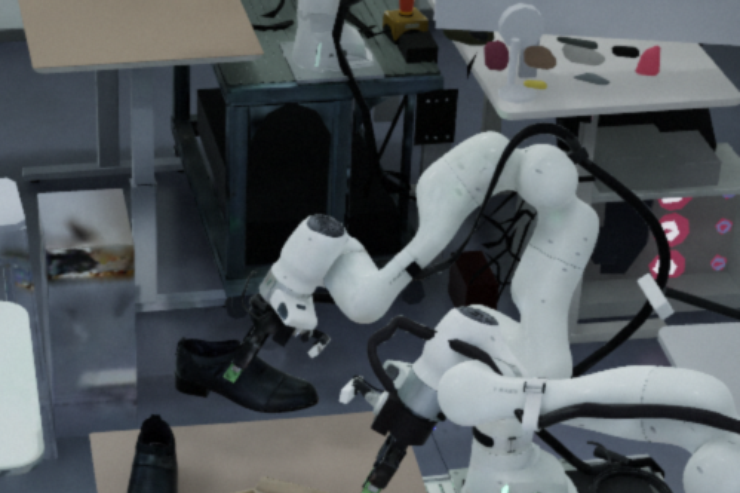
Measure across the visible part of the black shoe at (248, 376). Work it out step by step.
Physical span ≈ 27.0 cm
Edges: (175, 358), (317, 393)
Span in the image = √((317 − 175)² + (393 − 358)²) = 146 px
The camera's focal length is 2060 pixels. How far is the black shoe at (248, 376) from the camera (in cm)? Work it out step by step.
Distance from the camera = focal length × physical span / span in the image = 2060 × 27.0 / 146 = 381.0 cm
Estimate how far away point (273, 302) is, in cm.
367.0
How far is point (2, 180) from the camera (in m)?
5.186
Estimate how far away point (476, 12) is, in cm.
538.6
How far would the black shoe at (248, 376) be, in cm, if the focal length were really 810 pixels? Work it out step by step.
Distance from the camera = focal length × physical span / span in the image = 810 × 27.0 / 146 = 149.8 cm
